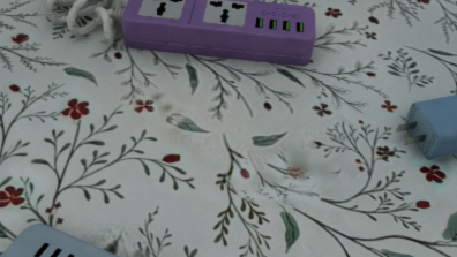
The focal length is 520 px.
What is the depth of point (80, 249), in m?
0.262
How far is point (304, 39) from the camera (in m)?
0.417
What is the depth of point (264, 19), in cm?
42.9
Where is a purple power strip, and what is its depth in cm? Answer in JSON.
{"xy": [219, 23], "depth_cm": 41.6}
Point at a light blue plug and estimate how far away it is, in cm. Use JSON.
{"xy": [428, 123], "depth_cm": 36.3}
